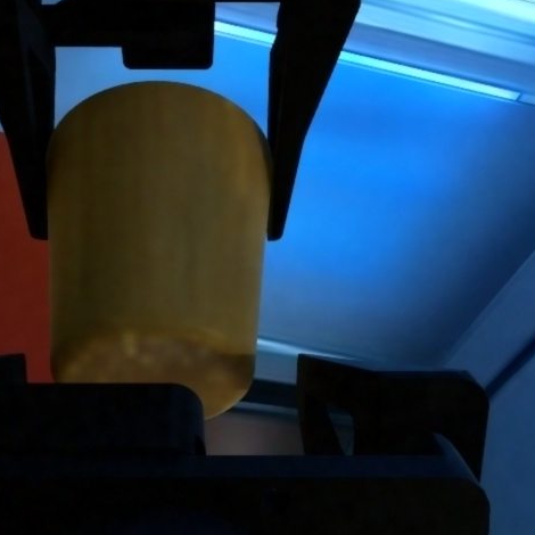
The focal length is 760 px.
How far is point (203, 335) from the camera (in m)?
0.186
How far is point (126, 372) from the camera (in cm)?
19.9
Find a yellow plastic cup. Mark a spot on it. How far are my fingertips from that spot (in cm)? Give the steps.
Where the fingertips would meet: pixel (161, 375), depth ≈ 21.5 cm
Yellow plastic cup: pixel (161, 309), depth ≈ 18.4 cm
Ahead = object depth - fingertip depth = 18.4 - 21.5 = -3.1 cm
Right of the fingertips ≈ 0.1 cm
Down from the fingertips ≈ -2.1 cm
Distance = √(ahead² + right² + down²) = √((-3.1)² + 0.1² + (-2.1)²) = 3.7 cm
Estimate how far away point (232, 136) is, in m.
0.224
